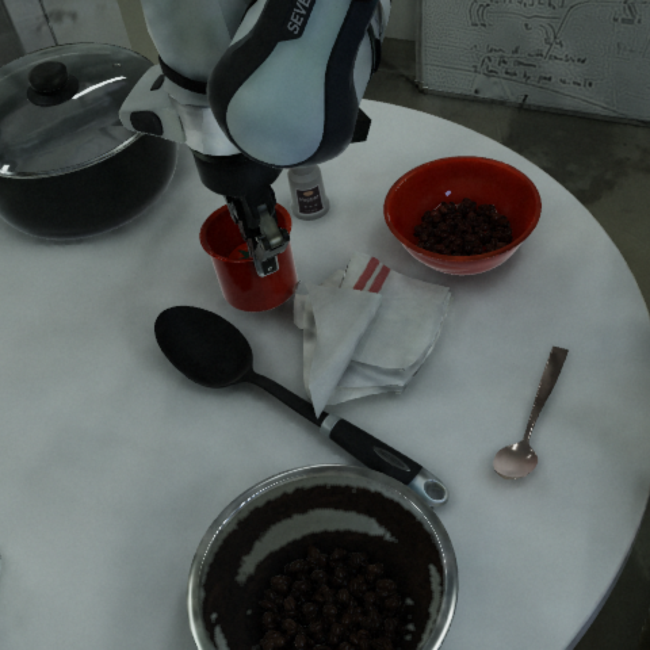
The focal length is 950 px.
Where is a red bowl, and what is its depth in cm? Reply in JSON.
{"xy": [520, 203], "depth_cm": 100.9}
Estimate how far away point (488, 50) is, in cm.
230.6
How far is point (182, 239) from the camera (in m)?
1.08
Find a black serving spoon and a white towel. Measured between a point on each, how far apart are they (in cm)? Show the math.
Black serving spoon: pixel (199, 336), depth ≈ 95.1 cm
White towel: pixel (375, 321), depth ≈ 89.6 cm
Offset across the image ≈ 17.5 cm
Depth offset = 95.1 - 89.6 = 5.5 cm
Straight-line distance = √(offset across the image² + depth offset²) = √(17.5² + 5.5²) = 18.3 cm
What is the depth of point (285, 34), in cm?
56.2
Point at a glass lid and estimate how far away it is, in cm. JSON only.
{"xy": [31, 119], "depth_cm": 104.9}
